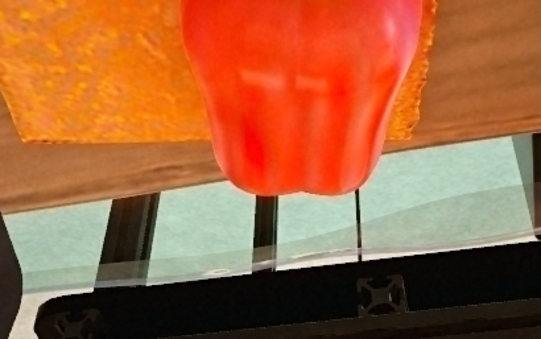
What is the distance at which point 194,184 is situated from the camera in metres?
0.237

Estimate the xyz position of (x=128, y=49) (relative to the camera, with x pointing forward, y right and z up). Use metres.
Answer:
(0.195, -0.035, 0.029)

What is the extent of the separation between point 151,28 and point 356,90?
0.222ft

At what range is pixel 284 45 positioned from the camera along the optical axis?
13.8 cm

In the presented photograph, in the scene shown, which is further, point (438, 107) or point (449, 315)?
point (449, 315)

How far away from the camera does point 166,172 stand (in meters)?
0.233

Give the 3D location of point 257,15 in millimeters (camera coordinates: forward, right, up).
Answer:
(137, -2, 27)

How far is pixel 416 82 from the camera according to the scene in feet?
0.655

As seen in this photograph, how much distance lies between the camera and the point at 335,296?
1.164 ft

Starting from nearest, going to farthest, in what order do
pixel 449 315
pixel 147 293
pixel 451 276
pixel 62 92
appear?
pixel 62 92 < pixel 449 315 < pixel 451 276 < pixel 147 293

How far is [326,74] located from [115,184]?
11.5 centimetres

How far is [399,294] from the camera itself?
34.4 centimetres

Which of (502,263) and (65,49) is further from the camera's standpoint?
(502,263)

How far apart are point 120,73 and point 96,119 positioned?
1.9 centimetres

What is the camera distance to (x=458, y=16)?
18.7 centimetres

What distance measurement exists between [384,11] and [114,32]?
0.079 m

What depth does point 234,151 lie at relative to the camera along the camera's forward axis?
0.550 ft
